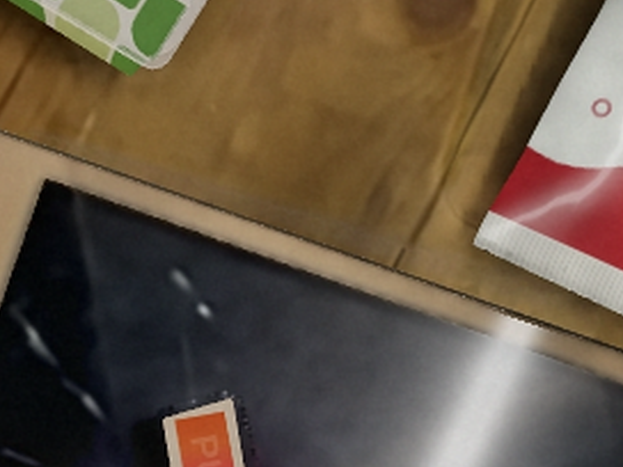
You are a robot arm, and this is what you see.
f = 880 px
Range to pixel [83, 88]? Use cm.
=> 18.2 cm
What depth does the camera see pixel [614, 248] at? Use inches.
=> 8.1 in
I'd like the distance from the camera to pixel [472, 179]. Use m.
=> 0.205 m
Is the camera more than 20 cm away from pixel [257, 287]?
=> no
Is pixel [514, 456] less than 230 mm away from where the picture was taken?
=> yes
